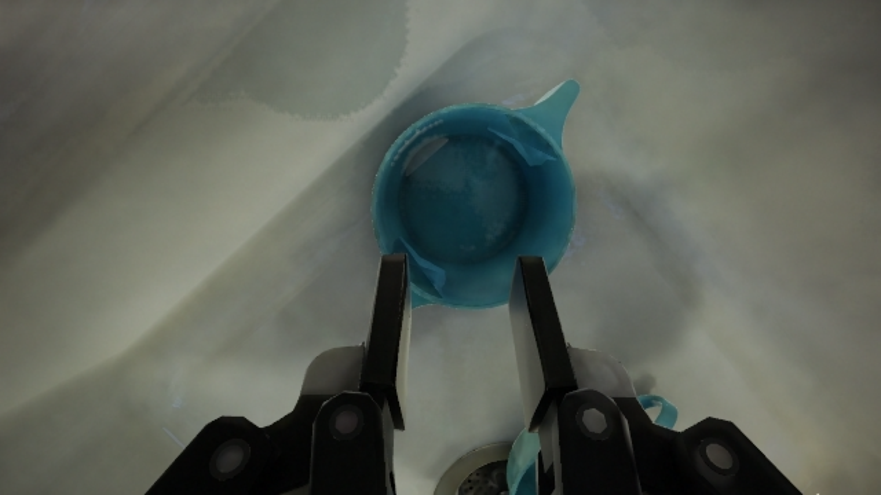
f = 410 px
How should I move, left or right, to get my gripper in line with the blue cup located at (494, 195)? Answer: Right.
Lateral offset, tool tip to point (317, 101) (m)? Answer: Left by 0.044 m.
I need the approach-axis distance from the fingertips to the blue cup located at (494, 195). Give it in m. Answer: About 0.130 m.
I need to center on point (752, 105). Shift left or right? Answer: Right.
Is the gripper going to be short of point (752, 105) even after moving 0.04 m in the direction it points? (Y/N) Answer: Y.
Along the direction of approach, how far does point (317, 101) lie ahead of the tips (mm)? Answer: About 49 mm.
